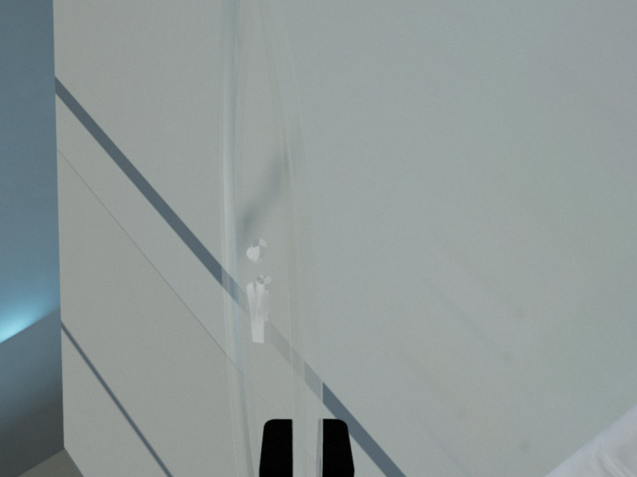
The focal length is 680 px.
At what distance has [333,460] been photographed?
164mm

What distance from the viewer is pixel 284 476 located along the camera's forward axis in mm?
161

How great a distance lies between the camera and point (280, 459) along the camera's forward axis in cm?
16.4

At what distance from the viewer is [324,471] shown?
161 mm

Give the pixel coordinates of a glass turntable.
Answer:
(284,306)

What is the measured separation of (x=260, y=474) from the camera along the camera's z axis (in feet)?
0.527

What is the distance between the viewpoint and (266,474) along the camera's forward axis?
0.526 feet

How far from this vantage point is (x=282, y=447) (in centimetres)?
16.8

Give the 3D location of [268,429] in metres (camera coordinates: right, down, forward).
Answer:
(-0.013, 0.049, 0.174)

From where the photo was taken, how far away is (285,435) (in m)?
0.172

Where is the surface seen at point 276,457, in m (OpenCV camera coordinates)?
(-0.010, 0.053, 0.165)
